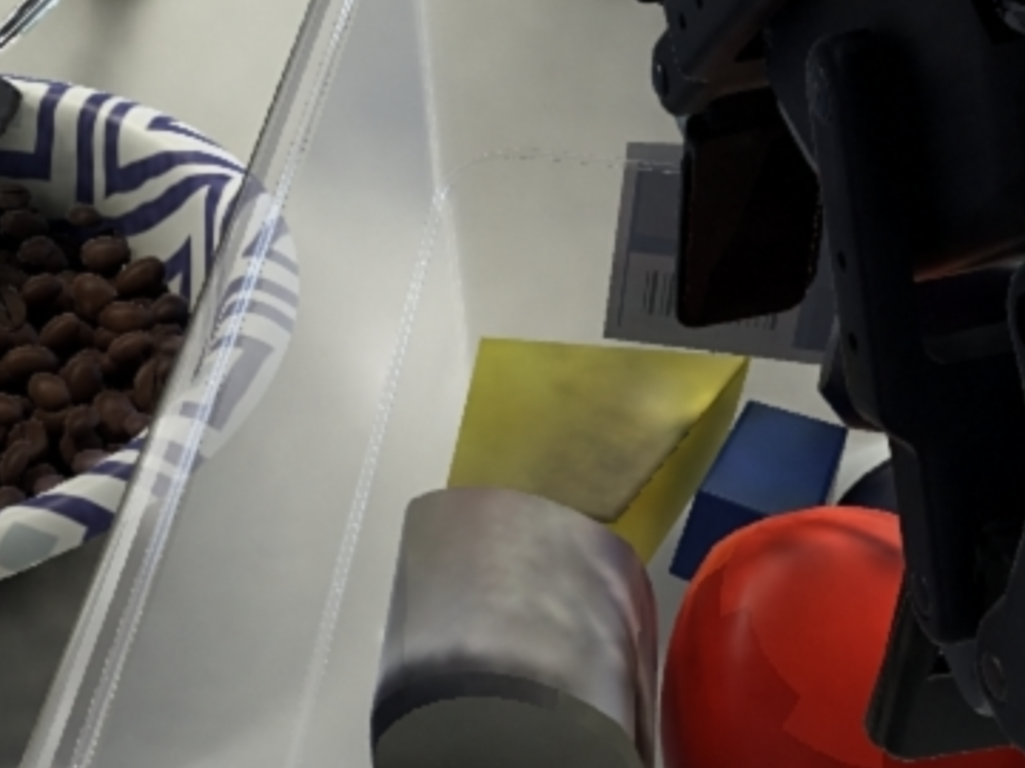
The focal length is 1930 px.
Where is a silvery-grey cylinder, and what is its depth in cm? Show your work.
Pixel: (522, 635)
Edge pixels: (378, 667), (654, 713)
Size in pixels = sqrt((654 - 378)^2 + (713 - 667)^2) = 280 px
Actual size: about 4.2 cm
Depth = focal length * actual size / size in pixels = 1930 * 4.2 / 280 = 28.9 cm
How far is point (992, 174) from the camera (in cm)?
18.4
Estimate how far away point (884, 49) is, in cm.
20.2
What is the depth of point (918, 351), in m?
0.205
